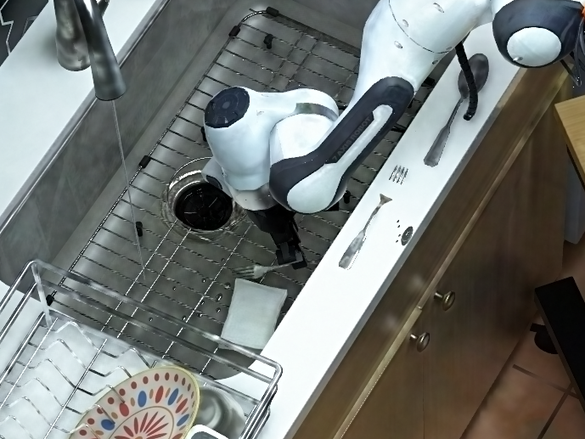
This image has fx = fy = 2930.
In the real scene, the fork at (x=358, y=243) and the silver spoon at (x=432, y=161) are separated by 0.16 m, point to point.
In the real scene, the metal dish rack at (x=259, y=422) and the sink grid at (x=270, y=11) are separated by 0.90 m, point to point.
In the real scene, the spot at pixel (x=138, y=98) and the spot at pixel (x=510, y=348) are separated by 0.91 m, point to point.
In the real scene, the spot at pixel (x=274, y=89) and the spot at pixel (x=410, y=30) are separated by 0.63 m, point to point.
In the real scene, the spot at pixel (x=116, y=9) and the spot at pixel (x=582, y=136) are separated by 0.70 m, point to point.
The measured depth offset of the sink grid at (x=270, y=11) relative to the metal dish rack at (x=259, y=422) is 0.70 m.
